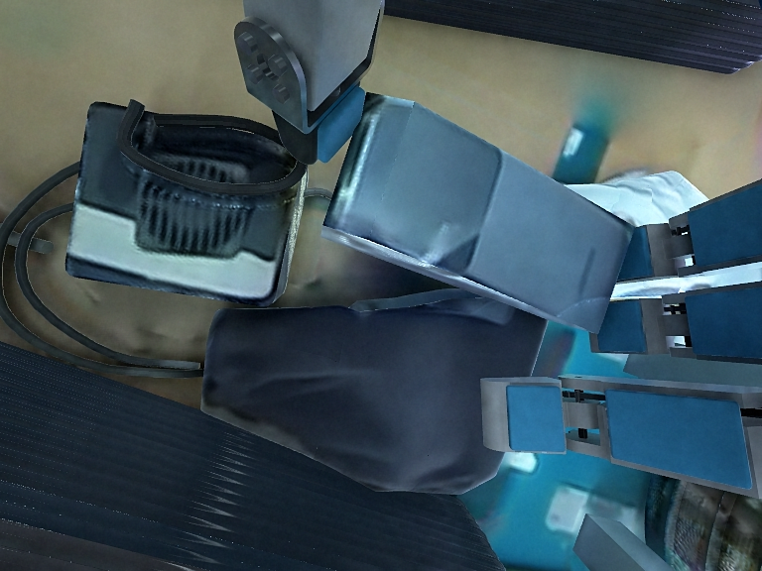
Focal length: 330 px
Depth-wise, of the rectangular box @ (559, 236) and the black cable @ (181, 374), the nearer is the rectangular box.
Depth-wise, of the dark grey cloth @ (397, 405) and the black trays @ (606, 40), the nearer is the dark grey cloth.
The true width of the rectangular box @ (559, 236) is 5.9 centimetres.
